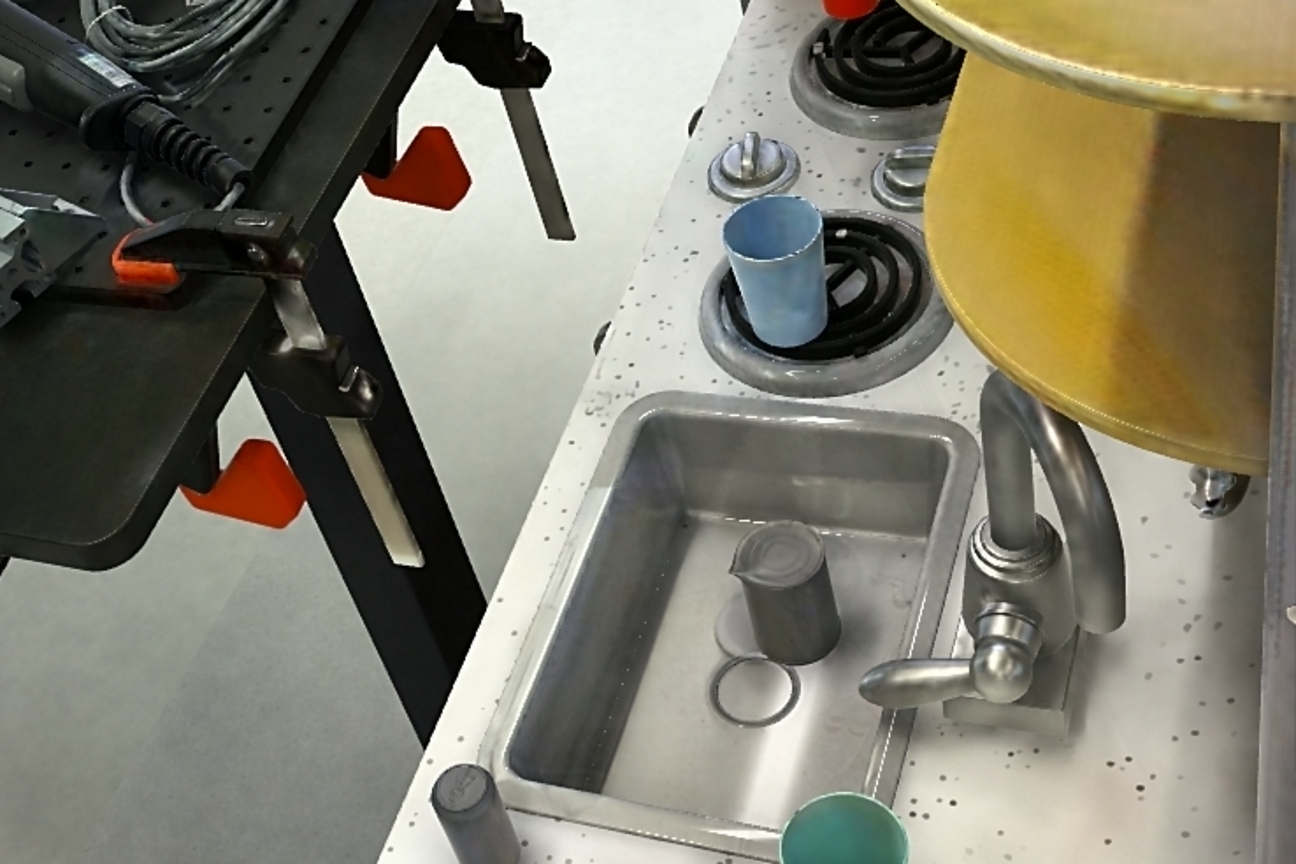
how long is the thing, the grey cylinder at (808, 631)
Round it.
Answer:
7 cm
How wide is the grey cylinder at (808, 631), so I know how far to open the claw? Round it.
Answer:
4 cm
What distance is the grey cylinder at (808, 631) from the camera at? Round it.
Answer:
95 cm
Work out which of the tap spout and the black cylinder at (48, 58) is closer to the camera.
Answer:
the tap spout
